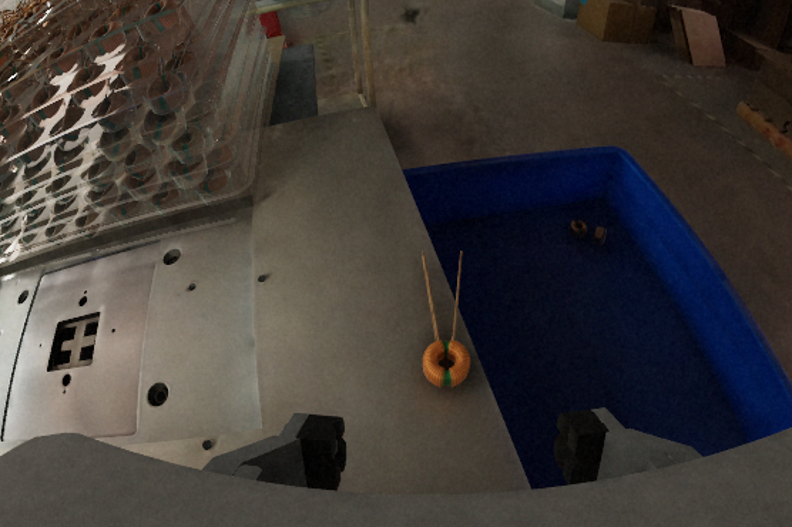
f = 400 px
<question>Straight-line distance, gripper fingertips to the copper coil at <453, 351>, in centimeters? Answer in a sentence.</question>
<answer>The distance separating the copper coil at <453, 351> from the fingertips is 6 cm.</answer>
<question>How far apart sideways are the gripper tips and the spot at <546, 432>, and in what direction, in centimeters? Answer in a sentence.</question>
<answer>Compared with the fingertips, the spot at <546, 432> sits off to the side by 9 cm right.</answer>
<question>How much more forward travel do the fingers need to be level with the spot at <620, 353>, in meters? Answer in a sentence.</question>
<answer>The remaining forward travel before the fingers are even with the spot at <620, 353> is 0.24 m.</answer>
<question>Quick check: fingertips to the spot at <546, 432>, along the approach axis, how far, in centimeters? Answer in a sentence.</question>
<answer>The gripper's remaining advance to be level with the spot at <546, 432> is 19 cm.</answer>
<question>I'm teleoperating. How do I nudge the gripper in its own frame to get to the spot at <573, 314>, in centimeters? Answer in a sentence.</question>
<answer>The TCP reaches the spot at <573, 314> after a tool-frame translation of 14 cm right, 3 cm down and 27 cm forward.</answer>
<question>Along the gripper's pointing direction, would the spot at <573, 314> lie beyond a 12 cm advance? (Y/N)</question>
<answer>Y</answer>
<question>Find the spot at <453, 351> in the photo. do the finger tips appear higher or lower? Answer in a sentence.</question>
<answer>The finger tips are lower in the photo.</answer>
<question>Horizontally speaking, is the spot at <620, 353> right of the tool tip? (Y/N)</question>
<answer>Y</answer>
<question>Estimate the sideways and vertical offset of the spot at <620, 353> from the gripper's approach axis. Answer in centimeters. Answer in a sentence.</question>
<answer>The in-plane displacement from the gripper axis to the spot at <620, 353> amounts to 18 cm right and 6 cm down.</answer>
